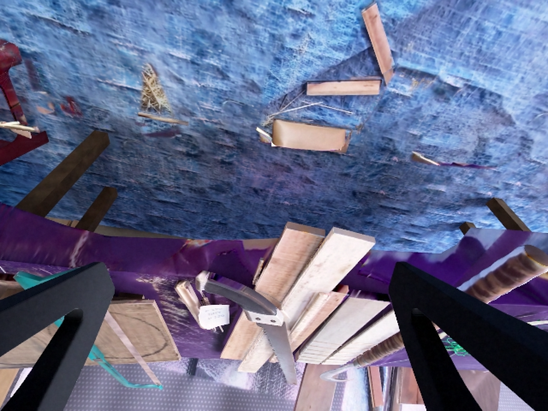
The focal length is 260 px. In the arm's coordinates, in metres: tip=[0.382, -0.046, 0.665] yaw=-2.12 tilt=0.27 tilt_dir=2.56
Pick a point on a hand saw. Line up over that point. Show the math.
Hand saw: pixel (227, 287)
Going straight down, the gripper lands at: (273, 2)
Offset right in the picture ~ -0.064 m
Offset up in the picture ~ -0.285 m
Picture right, in the arm's axes = (cos(yaw), sin(yaw)) = (cos(-2.12), sin(-2.12)) = (-0.522, -0.853)
Picture up, in the arm's axes = (-sin(yaw), cos(yaw)) = (0.853, -0.522)
Move = offset right * picture right + offset up * picture up = -0.064 * (-0.522, -0.853) + (-0.285) * (0.853, -0.522) = (-0.210, 0.203) m
Target = tip + move = (0.382, -0.046) + (-0.210, 0.203) = (0.172, 0.157) m
Distance to move = sqrt((-0.210)**2 + 0.203**2) = 0.292 m
Lined up to begin with (within 0.02 m)? 0.292 >= 0.02, so no
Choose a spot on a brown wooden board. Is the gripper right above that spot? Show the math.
Brown wooden board: pixel (131, 316)
Going straight down, the gripper lands at: (273, 2)
Offset right in the picture ~ -0.224 m
Offset up in the picture ~ -0.342 m
Picture right, in the arm's axes = (cos(yaw), sin(yaw)) = (cos(-2.12), sin(-2.12)) = (-0.522, -0.853)
Picture up, in the arm's axes = (-sin(yaw), cos(yaw)) = (0.853, -0.522)
Move = offset right * picture right + offset up * picture up = -0.224 * (-0.522, -0.853) + (-0.342) * (0.853, -0.522) = (-0.175, 0.370) m
Target = tip + move = (0.382, -0.046) + (-0.175, 0.370) = (0.207, 0.324) m
Distance to move = sqrt((-0.175)**2 + 0.370**2) = 0.409 m
Lined up (within 0.02 m)? 0.409 >= 0.02, so no
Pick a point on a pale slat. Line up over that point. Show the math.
Pale slat: pixel (366, 306)
Going straight down, the gripper lands at: (273, 2)
Offset right in the picture ~ 0.163 m
Offset up in the picture ~ -0.343 m
Picture right, in the arm's axes = (cos(yaw), sin(yaw)) = (cos(-2.12), sin(-2.12)) = (-0.522, -0.853)
Picture up, in the arm's axes = (-sin(yaw), cos(yaw)) = (0.853, -0.522)
Move = offset right * picture right + offset up * picture up = 0.163 * (-0.522, -0.853) + (-0.343) * (0.853, -0.522) = (-0.378, 0.040) m
Target = tip + move = (0.382, -0.046) + (-0.378, 0.040) = (0.004, -0.006) m
Distance to move = sqrt((-0.378)**2 + 0.040**2) = 0.380 m
Lined up to begin with (within 0.02 m)? 0.380 >= 0.02, so no
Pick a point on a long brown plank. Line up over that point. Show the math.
Long brown plank: pixel (288, 247)
Going straight down, the gripper lands at: (273, 2)
Offset right in the picture ~ 0.027 m
Offset up in the picture ~ -0.189 m
Picture right, in the arm's axes = (cos(yaw), sin(yaw)) = (cos(-2.12), sin(-2.12)) = (-0.522, -0.853)
Picture up, in the arm's axes = (-sin(yaw), cos(yaw)) = (0.853, -0.522)
Move = offset right * picture right + offset up * picture up = 0.027 * (-0.522, -0.853) + (-0.189) * (0.853, -0.522) = (-0.175, 0.076) m
Target = tip + move = (0.382, -0.046) + (-0.175, 0.076) = (0.207, 0.030) m
Distance to move = sqrt((-0.175)**2 + 0.076**2) = 0.191 m
Lined up to begin with (within 0.02 m)? 0.191 >= 0.02, so no
